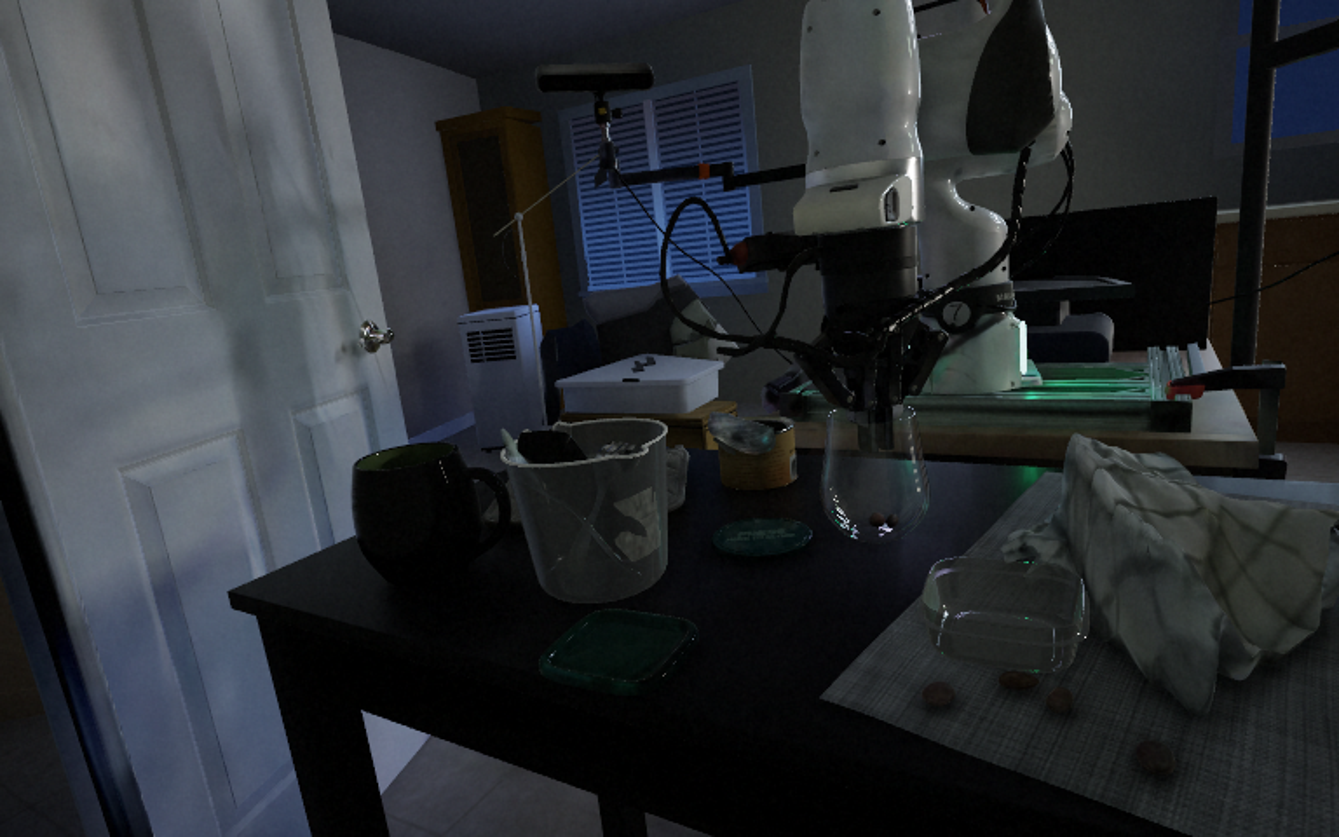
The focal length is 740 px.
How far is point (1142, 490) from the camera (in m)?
0.486
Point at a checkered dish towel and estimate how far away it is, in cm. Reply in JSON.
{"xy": [1177, 553], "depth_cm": 39.8}
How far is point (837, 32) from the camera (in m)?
0.520
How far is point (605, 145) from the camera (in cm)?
111.1
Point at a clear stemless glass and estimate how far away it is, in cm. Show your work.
Position in the image: (876, 504)
Endpoints: (873, 424), (876, 542)
Span in pixels = √((876 - 873)² + (542 - 424)²) = 118 px
True span ≈ 10.0 cm
Depth = focal length · true span / span in pixels = 740 · 10.0 / 118 = 62.7 cm
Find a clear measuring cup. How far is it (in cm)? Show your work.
Position in the image: (597, 515)
Endpoints: (518, 510), (667, 510)
Span in pixels = 667 - 518 = 149 px
True span ≈ 11.4 cm
Depth = focal length · true span / span in pixels = 740 · 11.4 / 149 = 56.6 cm
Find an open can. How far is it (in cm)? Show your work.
Position in the image: (745, 462)
Endpoints: (718, 451), (794, 451)
Span in pixels = 794 - 718 = 76 px
True span ≈ 8.1 cm
Depth = focal length · true span / span in pixels = 740 · 8.1 / 76 = 78.9 cm
